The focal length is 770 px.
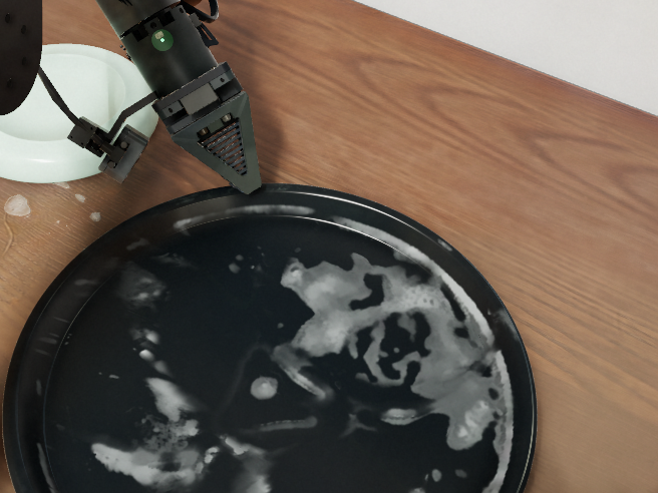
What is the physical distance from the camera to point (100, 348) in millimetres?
557

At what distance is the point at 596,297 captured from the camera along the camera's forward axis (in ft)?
2.06

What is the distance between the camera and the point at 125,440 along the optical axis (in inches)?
20.19

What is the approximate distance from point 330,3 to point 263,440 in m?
0.55

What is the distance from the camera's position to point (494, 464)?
52.0 centimetres

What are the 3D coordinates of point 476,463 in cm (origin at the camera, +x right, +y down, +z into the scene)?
(9.9, 14.6, 52.2)

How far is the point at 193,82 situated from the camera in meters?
0.57

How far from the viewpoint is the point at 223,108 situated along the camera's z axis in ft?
1.95

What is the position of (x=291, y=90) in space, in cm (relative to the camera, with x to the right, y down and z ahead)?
(-3.8, -15.6, 77.2)

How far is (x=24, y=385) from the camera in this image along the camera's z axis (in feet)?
1.69

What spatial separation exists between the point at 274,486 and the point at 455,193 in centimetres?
31.8

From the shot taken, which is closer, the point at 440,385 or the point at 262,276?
the point at 440,385

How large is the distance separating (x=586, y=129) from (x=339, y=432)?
0.42 metres

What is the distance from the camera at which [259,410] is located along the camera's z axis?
53.5 cm

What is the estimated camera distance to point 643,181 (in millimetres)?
724

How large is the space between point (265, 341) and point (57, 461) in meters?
0.16

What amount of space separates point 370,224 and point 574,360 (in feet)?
0.63

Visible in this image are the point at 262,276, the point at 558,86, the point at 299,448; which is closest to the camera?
the point at 299,448

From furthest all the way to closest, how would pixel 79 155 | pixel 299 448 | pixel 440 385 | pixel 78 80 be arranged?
pixel 78 80 → pixel 79 155 → pixel 440 385 → pixel 299 448

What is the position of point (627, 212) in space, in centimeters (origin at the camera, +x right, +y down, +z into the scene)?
(26.7, -3.0, 69.5)

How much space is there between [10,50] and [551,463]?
42.2 cm

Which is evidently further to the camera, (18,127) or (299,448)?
(18,127)

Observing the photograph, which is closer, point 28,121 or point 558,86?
point 28,121
